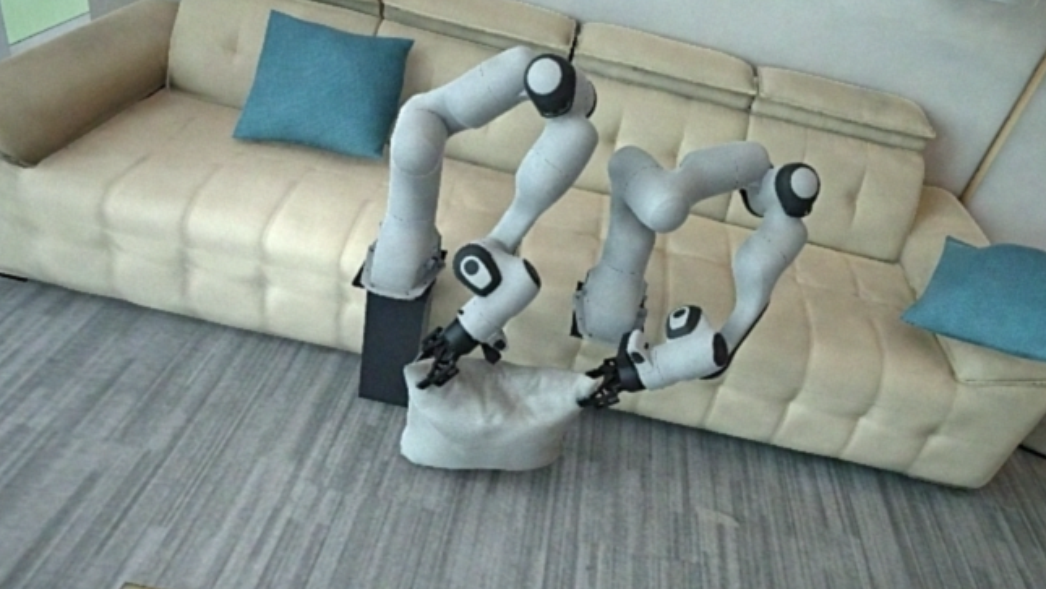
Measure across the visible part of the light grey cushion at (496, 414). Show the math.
Physical size ≈ 37.7 cm
Endpoints: (408, 410), (576, 418)
Size in the image = √((576 − 408)² + (418 − 410)²) = 168 px
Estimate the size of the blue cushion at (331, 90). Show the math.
Physical size ≈ 42.4 cm
Endpoints: (254, 74), (398, 104)
Size in the image = √((398 − 254)² + (104 − 74)²) = 147 px
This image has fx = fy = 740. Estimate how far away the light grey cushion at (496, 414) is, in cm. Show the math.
Distance = focal length × physical size / size in the image = 740 × 37.7 / 168 = 166.1 cm
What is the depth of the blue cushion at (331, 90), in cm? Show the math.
Distance = focal length × physical size / size in the image = 740 × 42.4 / 147 = 213.4 cm
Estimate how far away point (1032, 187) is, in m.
2.661
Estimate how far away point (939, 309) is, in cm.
191.9
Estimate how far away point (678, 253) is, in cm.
211.7
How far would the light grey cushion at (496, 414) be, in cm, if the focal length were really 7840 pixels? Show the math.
Distance = focal length × physical size / size in the image = 7840 × 37.7 / 168 = 1759.3 cm
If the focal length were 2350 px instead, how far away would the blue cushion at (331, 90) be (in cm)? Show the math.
Distance = focal length × physical size / size in the image = 2350 × 42.4 / 147 = 677.8 cm
